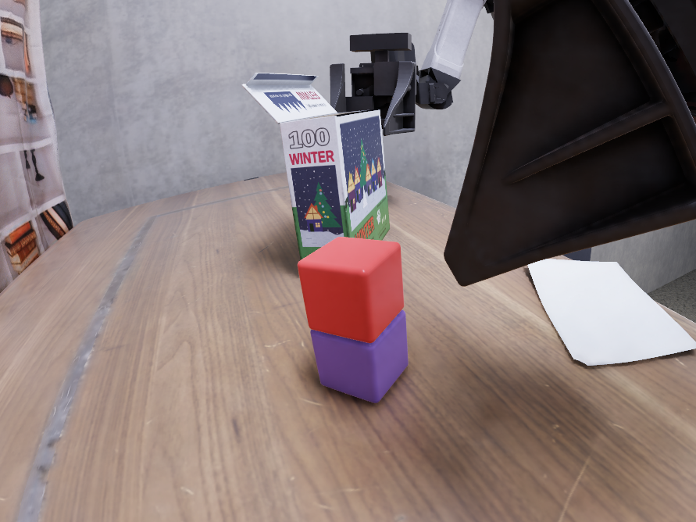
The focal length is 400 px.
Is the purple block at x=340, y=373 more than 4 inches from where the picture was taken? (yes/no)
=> Yes.
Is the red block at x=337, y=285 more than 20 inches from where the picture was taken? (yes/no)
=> No.
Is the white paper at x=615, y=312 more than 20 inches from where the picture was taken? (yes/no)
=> No.
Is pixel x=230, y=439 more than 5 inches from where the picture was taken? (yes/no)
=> Yes.
